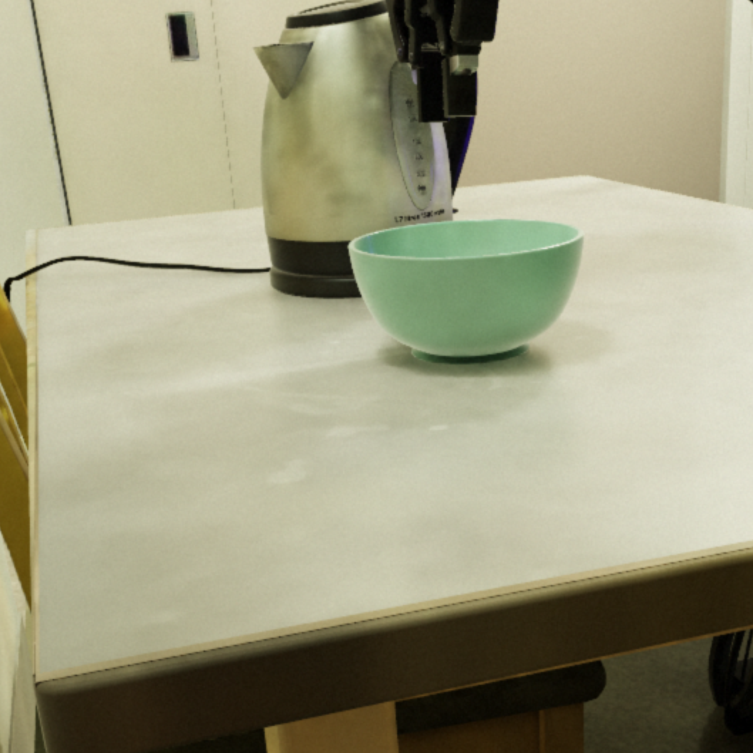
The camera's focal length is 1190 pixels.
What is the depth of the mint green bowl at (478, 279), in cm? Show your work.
Physical size ≈ 13.1 cm
Edge pixels: (360, 291), (571, 291)
Apparent size = 571 − 360 = 211 px
Depth = focal length × physical size / apparent size = 1190 × 13.1 / 211 = 73.9 cm
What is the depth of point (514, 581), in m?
0.450
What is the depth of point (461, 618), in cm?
43.1
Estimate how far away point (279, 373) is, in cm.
75.5
